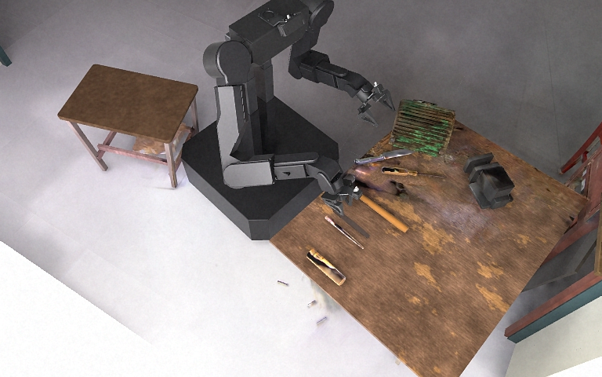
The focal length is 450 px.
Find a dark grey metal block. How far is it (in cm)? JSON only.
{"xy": [487, 193], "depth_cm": 162.3}
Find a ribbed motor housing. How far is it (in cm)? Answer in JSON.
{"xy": [418, 122], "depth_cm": 165.1}
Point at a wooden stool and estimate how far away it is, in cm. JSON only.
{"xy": [155, 111], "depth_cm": 210.6}
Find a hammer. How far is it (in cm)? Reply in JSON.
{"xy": [376, 207], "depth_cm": 162.1}
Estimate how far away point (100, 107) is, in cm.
211.2
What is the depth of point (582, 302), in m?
1.54
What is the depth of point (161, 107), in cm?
211.7
